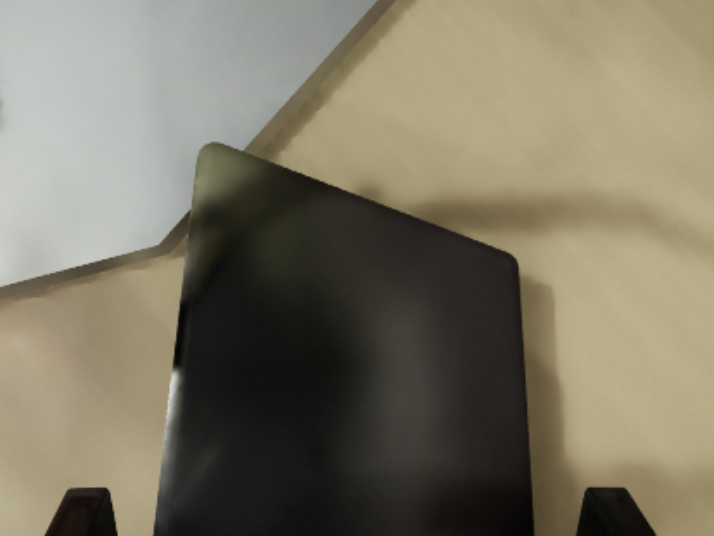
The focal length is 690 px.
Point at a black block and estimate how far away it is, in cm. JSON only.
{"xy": [306, 462], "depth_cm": 13.8}
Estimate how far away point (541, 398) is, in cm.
18.3
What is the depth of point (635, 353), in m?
0.18
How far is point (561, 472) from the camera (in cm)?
18.2
